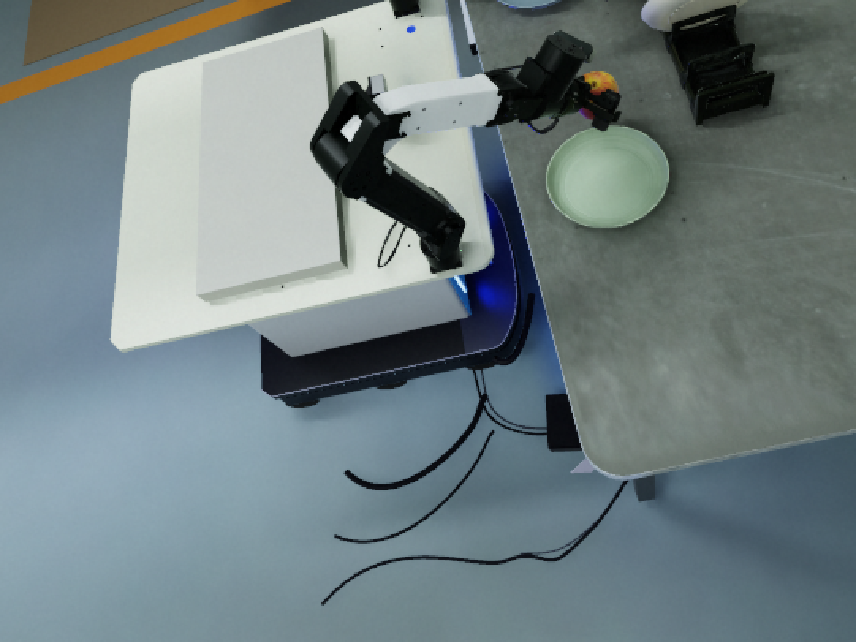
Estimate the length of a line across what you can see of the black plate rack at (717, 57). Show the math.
Real size ~ 17.8 cm
Edges: (702, 14), (739, 110)
Apparent size = sqrt((739 - 702)**2 + (110 - 14)**2) = 103 px
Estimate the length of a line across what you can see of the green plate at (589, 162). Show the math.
Real size ~ 19.7 cm
Edges: (546, 176), (669, 176)
Apparent size = 669 - 546 = 123 px
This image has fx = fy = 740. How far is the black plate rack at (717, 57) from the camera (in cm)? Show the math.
Distance from the camera = focal length * real size / apparent size = 740 * 17.8 / 103 = 127.9 cm
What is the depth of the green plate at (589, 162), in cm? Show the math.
Distance from the camera = focal length * real size / apparent size = 740 * 19.7 / 123 = 118.5 cm
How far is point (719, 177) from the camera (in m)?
1.190
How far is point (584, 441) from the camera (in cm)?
107.0
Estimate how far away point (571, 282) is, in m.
1.181
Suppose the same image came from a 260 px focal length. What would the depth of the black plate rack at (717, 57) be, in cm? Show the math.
Distance from the camera = focal length * real size / apparent size = 260 * 17.8 / 103 = 44.9 cm
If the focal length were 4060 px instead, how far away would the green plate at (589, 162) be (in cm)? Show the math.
Distance from the camera = focal length * real size / apparent size = 4060 * 19.7 / 123 = 650.3 cm
